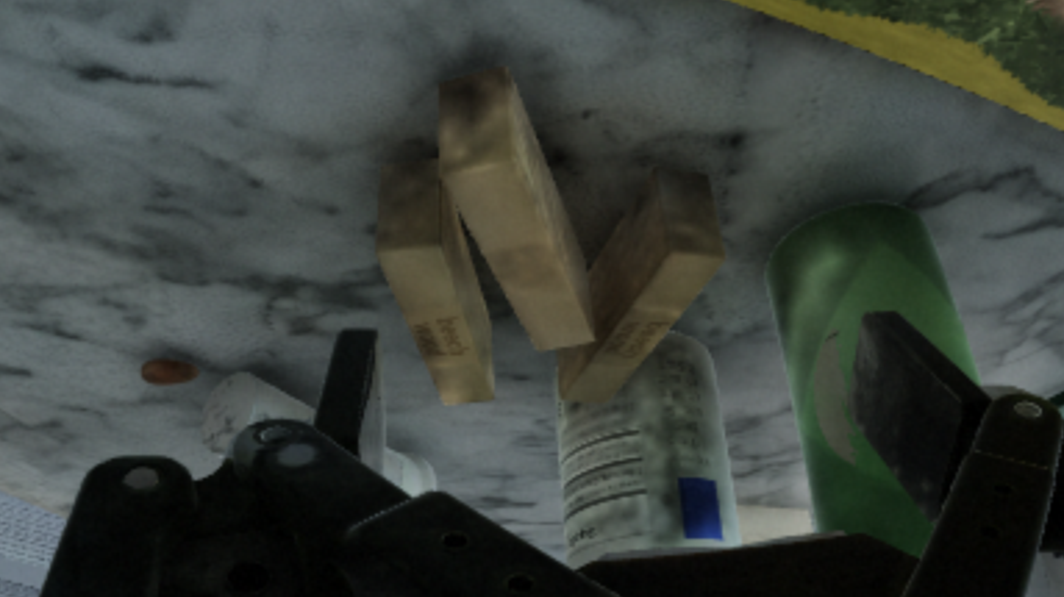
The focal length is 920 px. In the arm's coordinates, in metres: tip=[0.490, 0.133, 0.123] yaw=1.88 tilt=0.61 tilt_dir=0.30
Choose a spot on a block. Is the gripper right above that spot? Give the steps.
Block: pixel (529, 248)
Spot straight below the gripper: (588, 128)
Gap right in the image ~ -0.013 m
Gap up in the image ~ -0.009 m
Image right, in the arm's axes = (cos(yaw), sin(yaw)) = (cos(1.88), sin(1.88)) = (-0.304, 0.953)
Image up, in the arm's axes = (-sin(yaw), cos(yaw)) = (-0.953, -0.304)
Move = gap right * image right + gap up * image up = -0.013 * (-0.304, 0.953) + (-0.009) * (-0.953, -0.304) = (0.013, -0.010) m
Goal = tip + move = (0.490, 0.133) + (0.013, -0.010) = (0.503, 0.123) m
Distance to move = sqrt(0.013**2 + (-0.010)**2) = 0.016 m
Lined up (within 0.02 m)? 0.016 < 0.02, so yes
